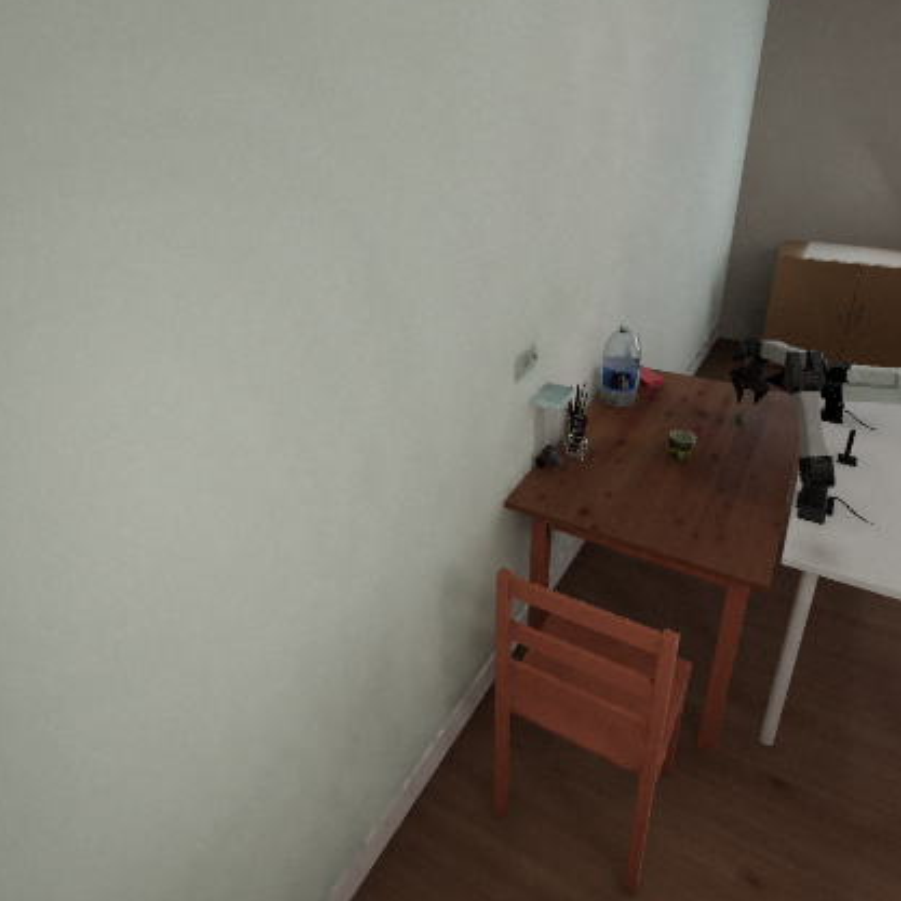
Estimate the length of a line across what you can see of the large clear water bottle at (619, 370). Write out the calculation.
Physical size ≈ 30.1 cm
Endpoints: (617, 405), (623, 331)
Apparent size = √((623 − 617)² + (405 − 331)²) = 74 px
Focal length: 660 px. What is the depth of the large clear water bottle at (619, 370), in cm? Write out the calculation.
Distance from the camera = focal length × physical size ÷ apparent size = 660 × 30.1 ÷ 74 = 268.5 cm
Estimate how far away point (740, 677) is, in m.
2.317
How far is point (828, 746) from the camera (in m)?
2.075
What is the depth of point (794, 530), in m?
1.872
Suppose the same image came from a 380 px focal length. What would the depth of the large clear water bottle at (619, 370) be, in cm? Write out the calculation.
Distance from the camera = focal length × physical size ÷ apparent size = 380 × 30.1 ÷ 74 = 154.6 cm
